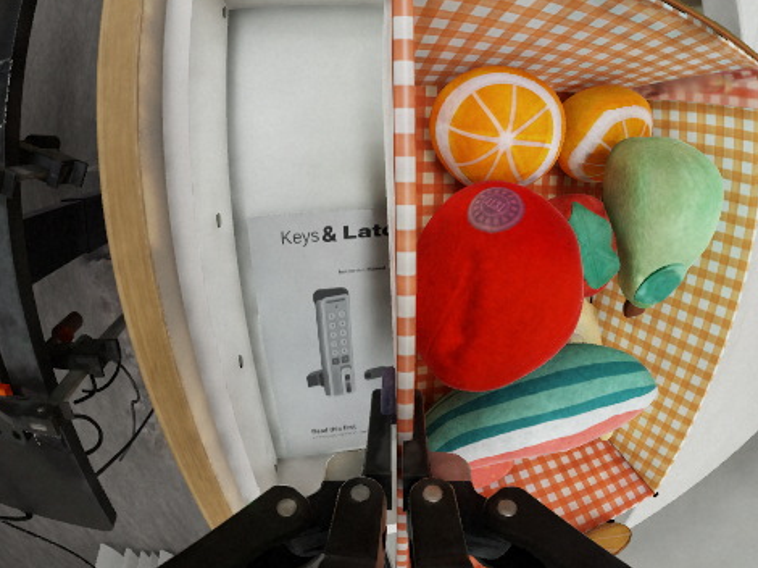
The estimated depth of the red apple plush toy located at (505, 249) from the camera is 11.5 cm.
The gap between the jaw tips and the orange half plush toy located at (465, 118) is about 11.2 cm.
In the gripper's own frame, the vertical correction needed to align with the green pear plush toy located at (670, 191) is 7.7 cm up.
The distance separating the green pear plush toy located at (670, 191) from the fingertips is 13.0 cm.
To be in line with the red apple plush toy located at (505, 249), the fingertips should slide 3.4 cm to the right.
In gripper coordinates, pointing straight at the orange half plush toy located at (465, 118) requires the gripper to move up.
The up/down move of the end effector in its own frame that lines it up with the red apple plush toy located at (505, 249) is 5.6 cm up.
